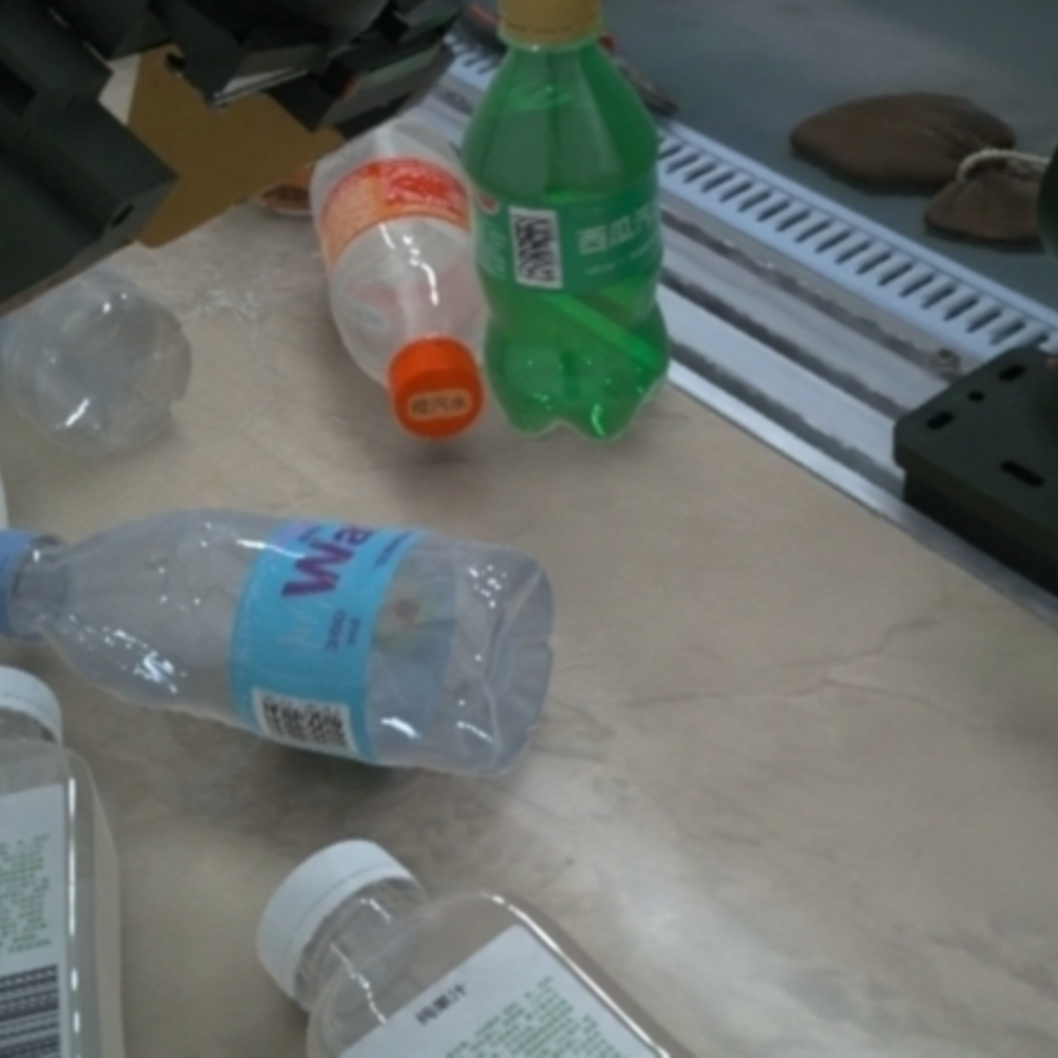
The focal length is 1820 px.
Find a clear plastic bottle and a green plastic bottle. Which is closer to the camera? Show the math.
Clear plastic bottle: at (216, 596), depth: about 48.6 cm
Green plastic bottle: at (570, 185), depth: about 54.9 cm
Depths: 48.6 < 54.9
Answer: clear plastic bottle
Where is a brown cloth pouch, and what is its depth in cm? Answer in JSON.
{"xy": [931, 152], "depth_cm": 73.9}
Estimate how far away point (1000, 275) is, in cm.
68.9
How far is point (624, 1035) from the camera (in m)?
0.392
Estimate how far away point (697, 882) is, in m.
0.473
